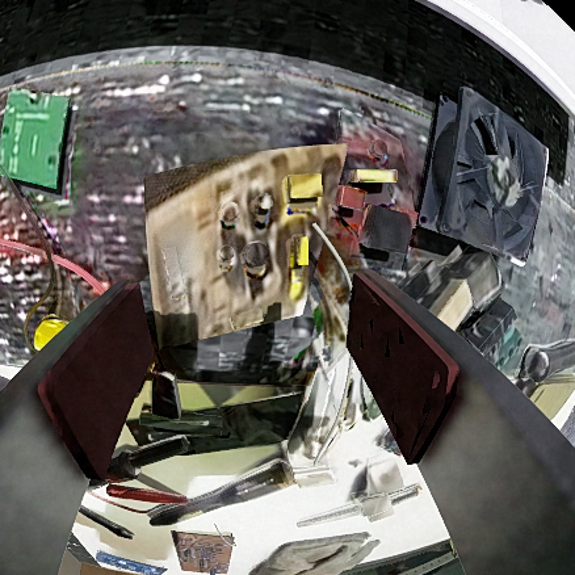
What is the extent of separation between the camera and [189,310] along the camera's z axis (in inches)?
5.54

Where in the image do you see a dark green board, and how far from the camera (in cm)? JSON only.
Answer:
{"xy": [255, 427], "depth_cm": 17.7}

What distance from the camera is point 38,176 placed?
0.341 ft

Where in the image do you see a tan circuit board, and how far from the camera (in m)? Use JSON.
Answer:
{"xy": [263, 202], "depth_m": 0.124}

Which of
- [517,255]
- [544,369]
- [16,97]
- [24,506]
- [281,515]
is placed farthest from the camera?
[281,515]

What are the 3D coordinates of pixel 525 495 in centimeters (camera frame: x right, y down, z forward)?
(2.7, 2.0, 2.0)

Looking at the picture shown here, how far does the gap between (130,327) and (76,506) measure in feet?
0.130

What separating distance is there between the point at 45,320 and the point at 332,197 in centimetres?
15.6

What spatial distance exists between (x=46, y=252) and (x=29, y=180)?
3.9 cm

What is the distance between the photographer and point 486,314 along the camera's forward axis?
0.179 meters

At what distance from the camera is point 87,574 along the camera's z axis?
0.460 metres

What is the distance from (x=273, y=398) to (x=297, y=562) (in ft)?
0.894

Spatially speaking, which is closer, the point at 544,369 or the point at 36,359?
the point at 36,359

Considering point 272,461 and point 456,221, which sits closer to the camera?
point 456,221

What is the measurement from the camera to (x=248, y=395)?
0.567 ft

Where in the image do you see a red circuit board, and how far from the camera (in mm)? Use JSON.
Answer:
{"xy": [377, 217], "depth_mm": 136}

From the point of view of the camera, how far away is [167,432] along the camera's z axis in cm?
16.8

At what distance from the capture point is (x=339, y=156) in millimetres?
129

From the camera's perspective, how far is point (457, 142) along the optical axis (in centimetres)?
12.1

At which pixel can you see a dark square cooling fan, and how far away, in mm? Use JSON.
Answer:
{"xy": [492, 198], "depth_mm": 135}

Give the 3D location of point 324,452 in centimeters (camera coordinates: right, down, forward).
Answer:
(3.0, 12.0, 19.9)
